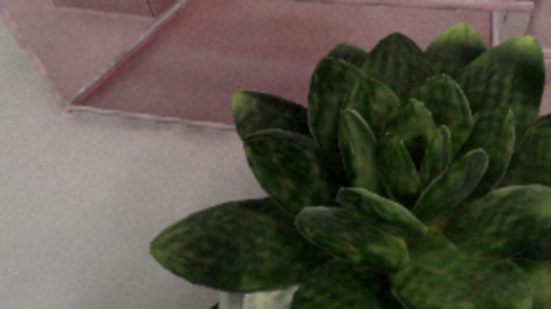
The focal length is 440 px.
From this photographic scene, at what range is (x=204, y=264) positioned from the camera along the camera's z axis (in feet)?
0.23

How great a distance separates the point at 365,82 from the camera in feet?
0.24

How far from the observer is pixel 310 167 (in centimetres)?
7.3

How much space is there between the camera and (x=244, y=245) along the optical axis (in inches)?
2.78

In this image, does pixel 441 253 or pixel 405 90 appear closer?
pixel 441 253

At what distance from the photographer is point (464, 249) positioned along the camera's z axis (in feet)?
0.18

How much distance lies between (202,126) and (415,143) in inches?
7.00

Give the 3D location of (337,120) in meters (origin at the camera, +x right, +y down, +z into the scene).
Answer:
(0.012, -0.006, 0.077)

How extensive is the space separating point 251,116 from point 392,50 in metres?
0.03

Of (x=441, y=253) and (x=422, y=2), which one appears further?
(x=422, y=2)

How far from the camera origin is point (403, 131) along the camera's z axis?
0.07 meters

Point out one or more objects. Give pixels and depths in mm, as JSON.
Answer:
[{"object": "green succulent", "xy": [384, 264], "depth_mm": 54}]

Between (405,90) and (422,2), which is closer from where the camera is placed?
(405,90)

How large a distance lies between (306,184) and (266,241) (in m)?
0.01

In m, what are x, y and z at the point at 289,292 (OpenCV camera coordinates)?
(0.004, 0.027, 0.086)

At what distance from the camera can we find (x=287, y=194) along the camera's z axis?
0.07 metres

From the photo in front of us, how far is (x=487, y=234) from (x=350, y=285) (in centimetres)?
2.1

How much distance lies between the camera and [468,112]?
66 millimetres
